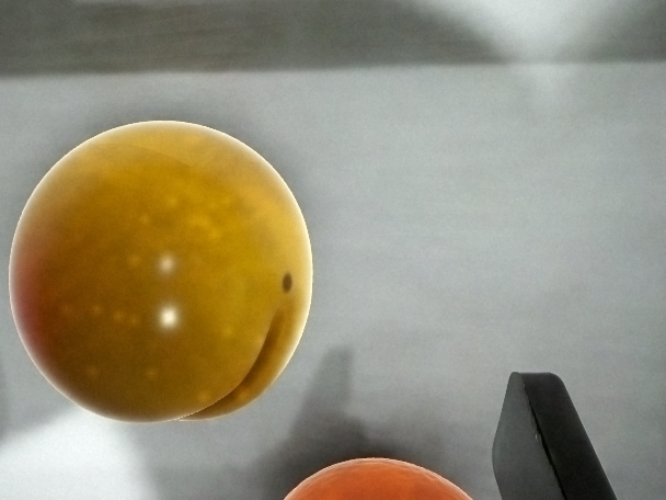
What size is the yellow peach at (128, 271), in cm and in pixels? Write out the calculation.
Physical size ≈ 5.5 cm
Opposite edges: (8, 271), (312, 271)
Size in the image = 312 - 8 = 304 px
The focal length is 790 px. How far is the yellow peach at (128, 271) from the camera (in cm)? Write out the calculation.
Distance = focal length · physical size / size in the image = 790 · 5.5 / 304 = 14.3 cm
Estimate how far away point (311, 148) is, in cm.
18.0
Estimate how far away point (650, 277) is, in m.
0.20
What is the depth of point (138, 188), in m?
0.13
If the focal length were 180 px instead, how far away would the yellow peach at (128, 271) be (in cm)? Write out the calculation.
Distance = focal length · physical size / size in the image = 180 · 5.5 / 304 = 3.3 cm
